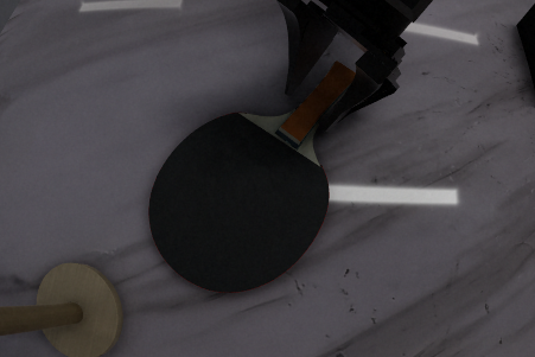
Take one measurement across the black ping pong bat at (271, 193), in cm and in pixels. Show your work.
True span ≈ 14.3 cm
Endpoints: (233, 112), (301, 256)
Span in the image = √((301 − 233)² + (256 − 112)²) = 159 px
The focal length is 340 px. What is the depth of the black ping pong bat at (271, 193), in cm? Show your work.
Distance from the camera = focal length × true span / span in the image = 340 × 14.3 / 159 = 30.6 cm
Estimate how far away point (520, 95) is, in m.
0.359
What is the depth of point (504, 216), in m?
0.302
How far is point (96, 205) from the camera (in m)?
0.287
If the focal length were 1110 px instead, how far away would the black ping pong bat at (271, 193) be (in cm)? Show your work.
Distance from the camera = focal length × true span / span in the image = 1110 × 14.3 / 159 = 99.8 cm
